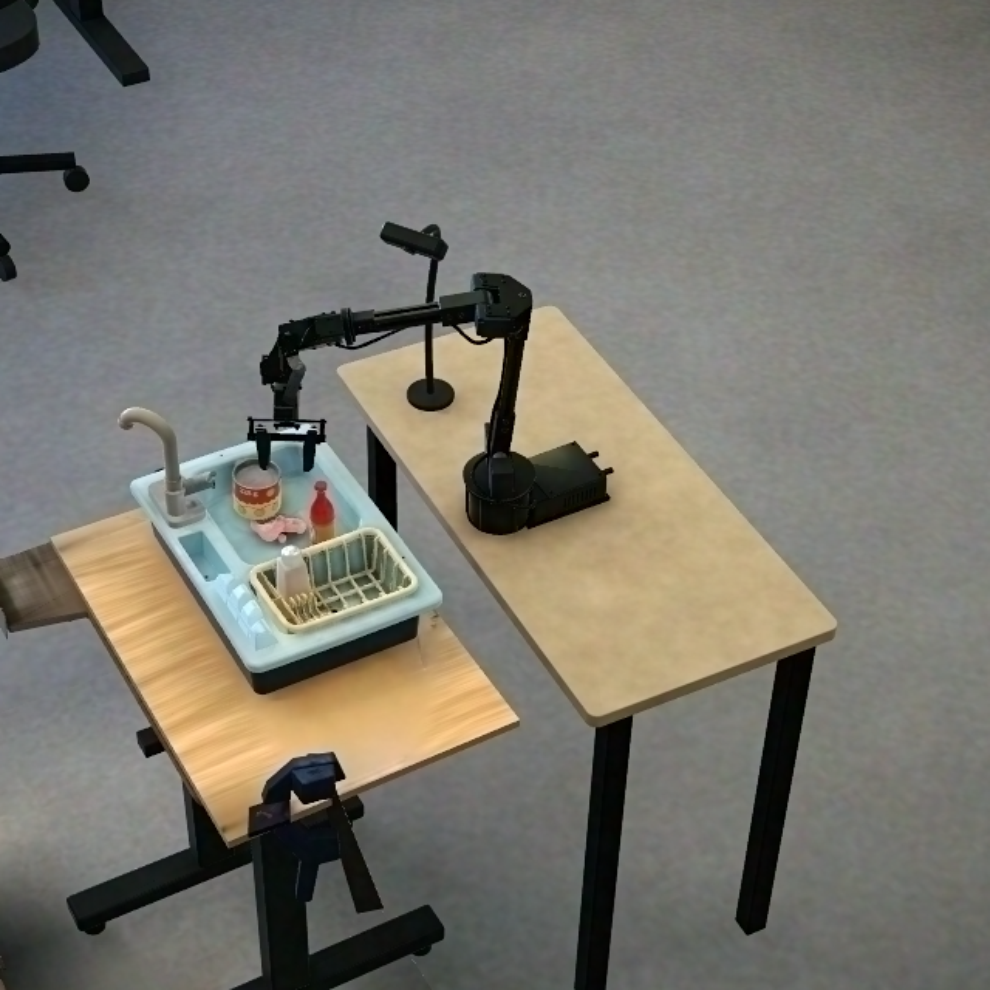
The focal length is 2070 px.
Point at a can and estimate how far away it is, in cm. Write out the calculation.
Pixel: (262, 506)
Opposite edges: (233, 500), (279, 500)
Apparent size = 279 - 233 = 46 px
Actual size ≈ 6.1 cm
Depth = focal length * actual size / apparent size = 2070 * 6.1 / 46 = 274.5 cm
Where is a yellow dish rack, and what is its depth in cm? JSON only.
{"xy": [271, 594], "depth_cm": 264.8}
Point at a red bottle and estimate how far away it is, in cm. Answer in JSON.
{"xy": [324, 512], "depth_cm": 269.4}
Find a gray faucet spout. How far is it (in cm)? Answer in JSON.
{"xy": [160, 427], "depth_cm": 260.2}
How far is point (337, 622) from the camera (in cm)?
256.7
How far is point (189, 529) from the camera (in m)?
2.69
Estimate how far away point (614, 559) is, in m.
2.83
